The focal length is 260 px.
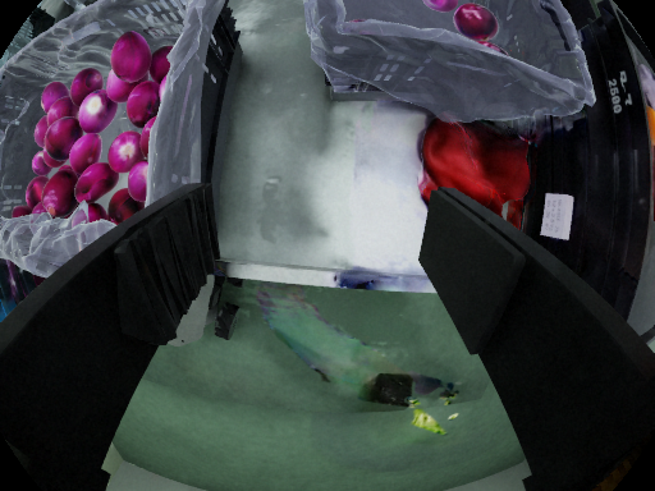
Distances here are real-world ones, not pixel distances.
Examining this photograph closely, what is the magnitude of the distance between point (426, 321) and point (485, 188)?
1.15 meters

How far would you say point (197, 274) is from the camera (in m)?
0.07

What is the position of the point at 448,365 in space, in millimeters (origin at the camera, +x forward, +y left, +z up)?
(1416, -774, -765)

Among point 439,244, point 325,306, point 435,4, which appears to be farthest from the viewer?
point 325,306

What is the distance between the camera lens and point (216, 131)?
0.32 meters

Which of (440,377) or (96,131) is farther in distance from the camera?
(440,377)

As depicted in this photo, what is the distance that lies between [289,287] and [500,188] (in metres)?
1.06

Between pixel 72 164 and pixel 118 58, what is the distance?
21.9cm

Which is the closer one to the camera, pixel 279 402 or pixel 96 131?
pixel 96 131

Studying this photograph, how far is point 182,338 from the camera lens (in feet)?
3.18

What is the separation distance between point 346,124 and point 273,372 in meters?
1.39

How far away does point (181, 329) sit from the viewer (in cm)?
96.0

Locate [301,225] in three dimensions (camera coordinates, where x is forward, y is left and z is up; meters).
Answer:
(0.429, 0.044, 0.033)

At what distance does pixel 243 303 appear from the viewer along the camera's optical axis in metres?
1.27

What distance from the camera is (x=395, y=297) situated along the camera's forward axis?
130.1 cm

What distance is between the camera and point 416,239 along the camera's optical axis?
1.455 ft

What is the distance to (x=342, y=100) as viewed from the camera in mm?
382
